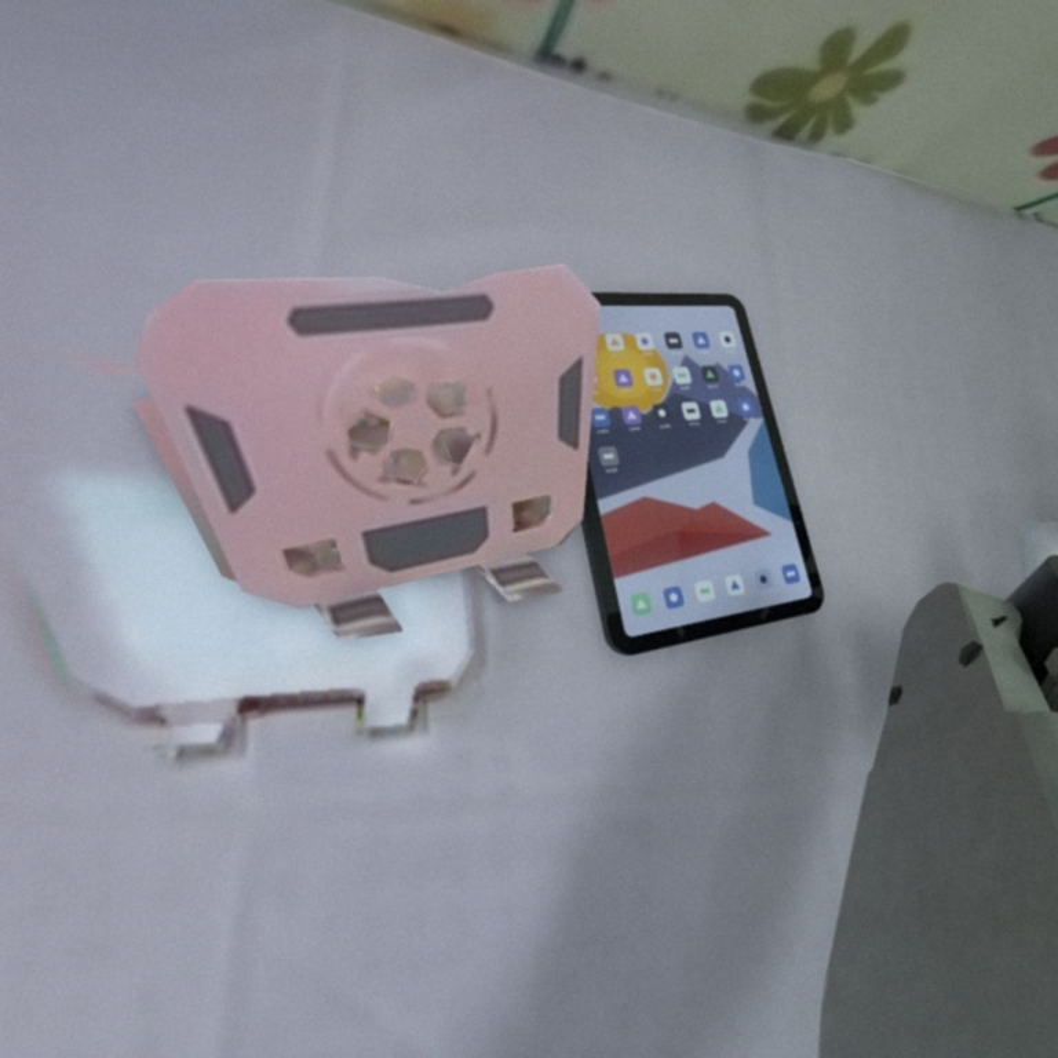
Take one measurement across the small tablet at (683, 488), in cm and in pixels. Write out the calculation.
Real size ≈ 20.2 cm
Edges: (638, 293), (718, 635)
Size in pixels = √((718 - 638)² + (635 - 293)²) = 351 px
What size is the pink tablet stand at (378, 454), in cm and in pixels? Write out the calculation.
Real size ≈ 18.2 cm
Edges: (164, 464), (588, 446)
Size in pixels = √((588 - 164)² + (464 - 446)²) = 424 px
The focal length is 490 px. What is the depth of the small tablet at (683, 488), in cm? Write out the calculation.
Distance = focal length × real size / size in pixels = 490 × 20.2 / 351 = 28.2 cm
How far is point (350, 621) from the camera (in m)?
0.20
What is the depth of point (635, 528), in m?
0.26
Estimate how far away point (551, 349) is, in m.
0.18
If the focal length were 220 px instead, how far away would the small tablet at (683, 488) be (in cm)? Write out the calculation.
Distance = focal length × real size / size in pixels = 220 × 20.2 / 351 = 12.7 cm
